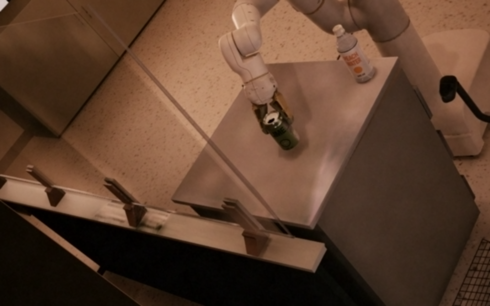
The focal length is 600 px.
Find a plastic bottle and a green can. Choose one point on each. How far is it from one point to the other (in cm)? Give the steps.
Plastic bottle: at (357, 62), depth ≈ 176.8 cm
Green can: at (285, 143), depth ≈ 174.1 cm
Difference across the image ≈ 32.0 cm
Depth difference = 176.8 − 174.1 = 2.7 cm
Total distance = √(difference across the image² + depth difference²) = √(32.0² + 2.7²) = 32.1 cm
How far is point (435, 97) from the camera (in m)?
2.40
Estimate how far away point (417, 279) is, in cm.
198.4
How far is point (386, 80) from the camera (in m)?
1.78
